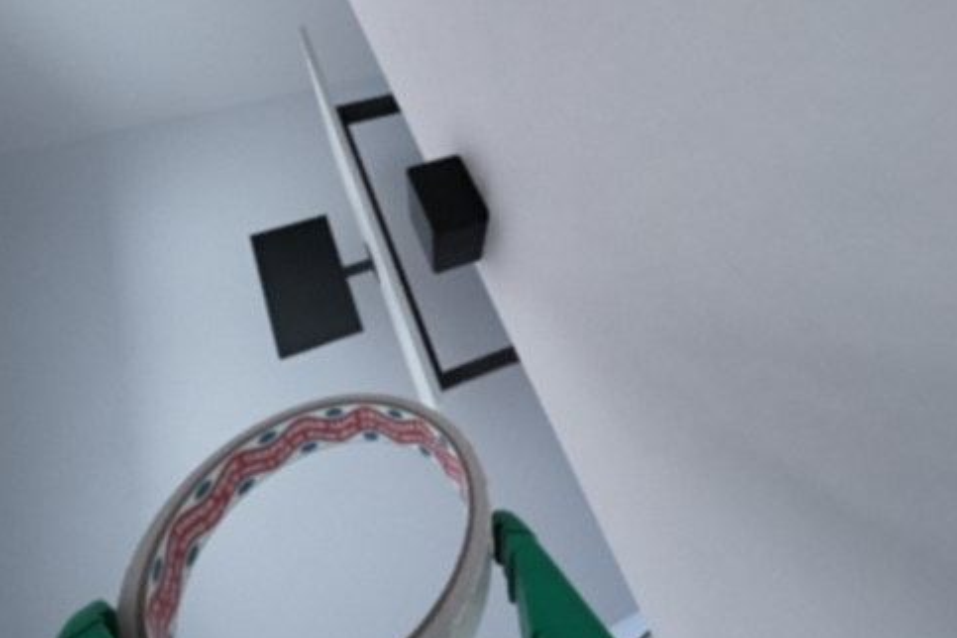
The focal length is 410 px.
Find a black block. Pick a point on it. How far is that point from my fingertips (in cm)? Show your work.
Where the fingertips would meet: pixel (444, 522), depth ≈ 11.6 cm
Black block: pixel (456, 222), depth ≈ 19.2 cm
Ahead = object depth - fingertip depth = 19.2 - 11.6 = 7.6 cm
Right of the fingertips ≈ 0.4 cm
Down from the fingertips ≈ -9.6 cm
Distance = √(ahead² + right² + down²) = √(7.6² + 0.4² + (-9.6)²) = 12.3 cm
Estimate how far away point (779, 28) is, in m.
0.059
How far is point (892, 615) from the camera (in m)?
0.072
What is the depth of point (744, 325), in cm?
8.2
